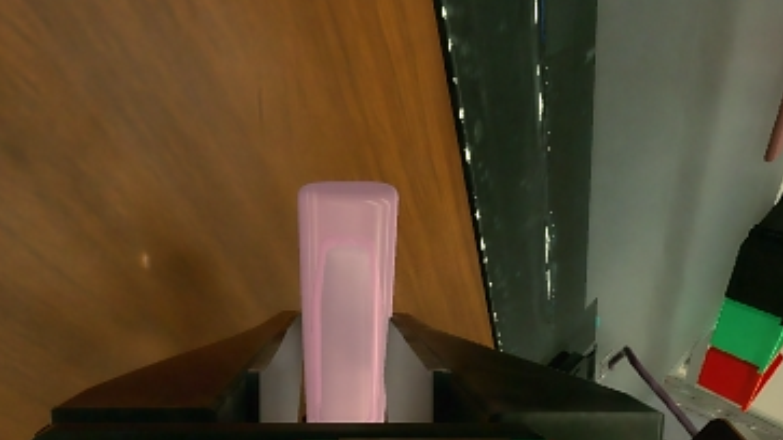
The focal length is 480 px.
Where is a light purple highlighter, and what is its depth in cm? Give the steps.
Pixel: (328, 268)
Edges: (301, 301), (392, 301)
Apparent span = 392 − 301 = 91 px
Real span ≈ 2.2 cm
Depth = focal length × real span ÷ apparent span = 480 × 2.2 ÷ 91 = 11.6 cm
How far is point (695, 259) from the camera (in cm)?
58.6
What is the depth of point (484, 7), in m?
0.22
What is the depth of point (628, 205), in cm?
40.4
